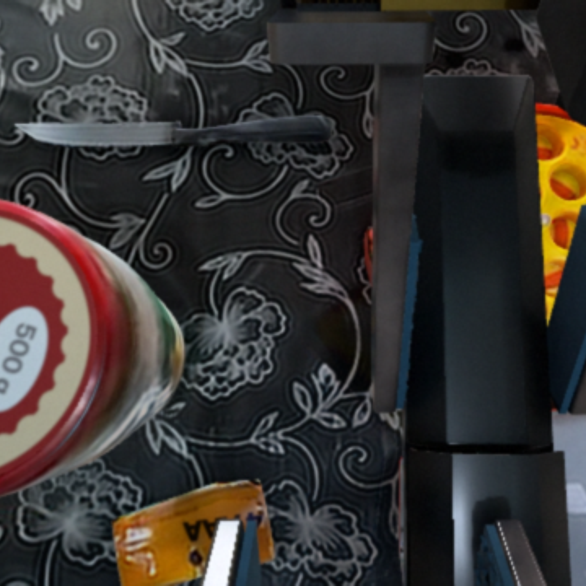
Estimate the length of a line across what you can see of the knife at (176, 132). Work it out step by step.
Physical size ~ 18.6 cm
Edge pixels: (32, 136), (331, 128)
Size in pixels = sqrt((331 - 32)**2 + (136 - 128)**2) = 299 px
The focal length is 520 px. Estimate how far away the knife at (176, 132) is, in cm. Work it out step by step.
Depth = focal length * physical size / size in pixels = 520 * 18.6 / 299 = 32.3 cm
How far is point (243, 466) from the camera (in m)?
0.294
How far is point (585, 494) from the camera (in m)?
0.245
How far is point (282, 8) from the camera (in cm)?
9.8
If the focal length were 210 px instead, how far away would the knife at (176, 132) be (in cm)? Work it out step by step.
Depth = focal length * physical size / size in pixels = 210 * 18.6 / 299 = 13.1 cm
